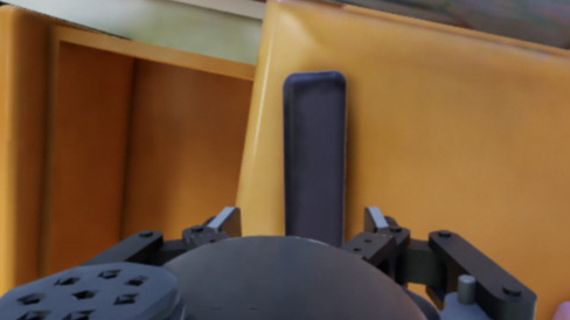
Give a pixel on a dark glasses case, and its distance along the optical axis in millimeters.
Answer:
(318, 146), 237 millimeters

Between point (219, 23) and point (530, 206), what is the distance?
2.032 feet

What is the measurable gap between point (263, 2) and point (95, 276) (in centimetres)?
44.6

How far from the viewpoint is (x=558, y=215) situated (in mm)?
246

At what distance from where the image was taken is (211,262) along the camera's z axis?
66 mm

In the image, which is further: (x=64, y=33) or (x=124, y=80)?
(x=124, y=80)

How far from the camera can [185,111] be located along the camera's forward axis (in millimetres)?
454

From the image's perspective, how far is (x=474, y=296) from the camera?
109 mm

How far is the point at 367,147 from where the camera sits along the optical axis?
253 millimetres

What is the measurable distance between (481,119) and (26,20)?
320 mm

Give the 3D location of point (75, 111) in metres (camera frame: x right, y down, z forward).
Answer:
(-0.177, -0.040, 0.363)

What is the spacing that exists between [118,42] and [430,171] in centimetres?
25.2

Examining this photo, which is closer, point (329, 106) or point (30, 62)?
point (329, 106)

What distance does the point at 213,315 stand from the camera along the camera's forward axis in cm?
4.7

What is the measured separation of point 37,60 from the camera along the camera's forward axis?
323 millimetres

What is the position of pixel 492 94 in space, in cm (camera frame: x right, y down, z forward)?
(13.0, -4.1, 24.0)

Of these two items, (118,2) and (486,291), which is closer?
(486,291)

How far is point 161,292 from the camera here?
0.019 m
